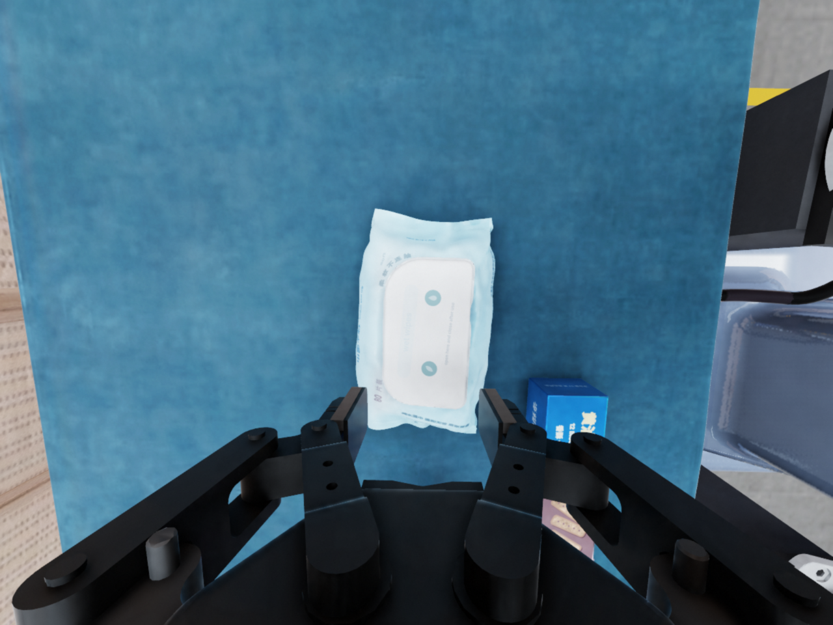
my fingertips and the spot at (x=226, y=414), less than 20cm apart?
a) No
b) Yes
a) No
How close are the fingertips to the spot at (x=455, y=101), distance-wise?
a) 14.0cm
b) 28.4cm
c) 6.9cm
b) 28.4cm
Would you need to slide right to line up with the spot at (x=530, y=389)?
a) No
b) Yes
b) Yes
How far does the arm still need to advance before the fingertips are even with the spot at (x=530, y=389)?
a) 4.3cm
b) 8.5cm
c) 16.8cm
d) 2.1cm
c) 16.8cm
